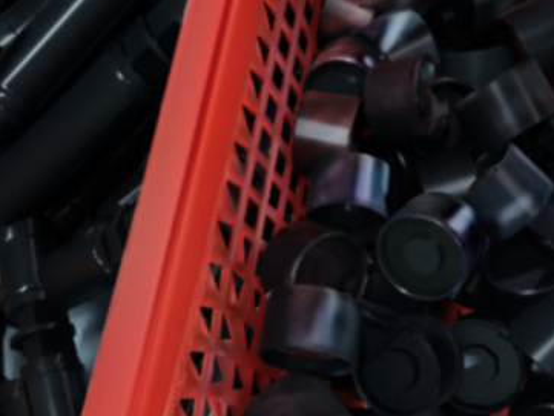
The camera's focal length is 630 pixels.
what depth is the spot at 522,203 at
1: 3.4 inches
2: 6.2 inches
Answer:
2
From this vantage point, how far off is the spot at 11,215?
1: 59.5 inches
2: 31.9 inches
3: 9.1 inches
4: 17.1 inches
Answer:
3
Work out how far the spot at 346,224 is from the camera's viewpoint.
1: 7.2 inches
2: 15.8 inches
3: 4.8 inches
4: 10.6 inches
Answer:
1
